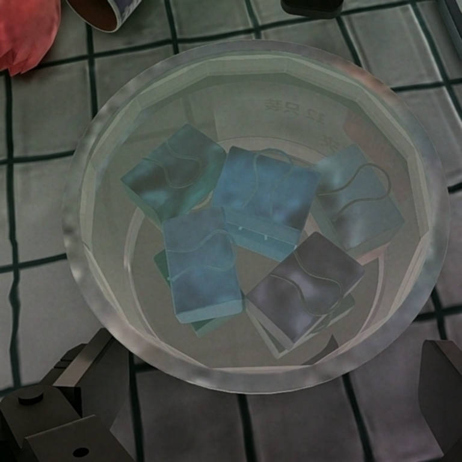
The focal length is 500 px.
How far apart sideways are the gripper tips and the surface at <52, 147>, and in what direction?
=> 9.3 cm left.
Going 11 cm along the direction the fingers point: short of the surface at <52, 147> still?
=> No.
move needed by the fingertips to reach the surface at <174, 414>, gripper frame
=> 3.2 cm left, then 2.7 cm down, then 1.0 cm forward.
The gripper should point straight at the surface at <168, 399>. How far must it move in each in-plane direction?
=> 3.5 cm left, then 2.4 cm down.
